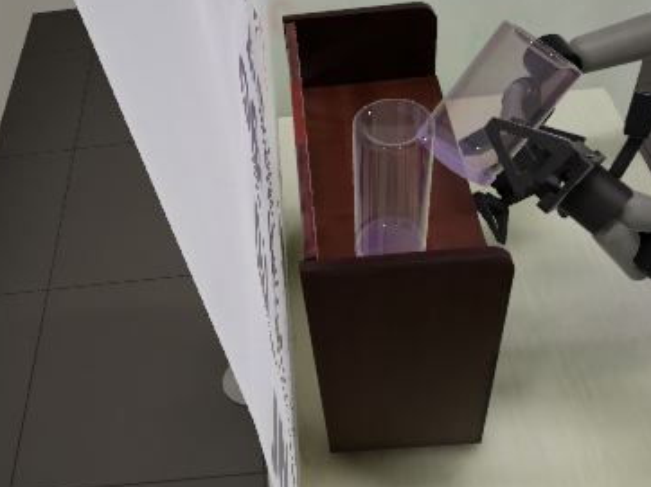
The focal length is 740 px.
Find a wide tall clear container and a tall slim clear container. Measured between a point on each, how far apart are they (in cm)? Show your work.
Wide tall clear container: pixel (524, 61), depth ~ 69.8 cm
Tall slim clear container: pixel (400, 221), depth ~ 68.4 cm
Offset in the image plane ~ 19.4 cm
Depth offset = 69.8 - 68.4 = 1.4 cm
Straight-line distance = sqrt(offset in the image plane**2 + depth offset**2) = sqrt(19.4**2 + 1.4**2) = 19.5 cm
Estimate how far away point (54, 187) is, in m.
2.394
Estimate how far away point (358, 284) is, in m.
0.654
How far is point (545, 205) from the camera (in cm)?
70.2
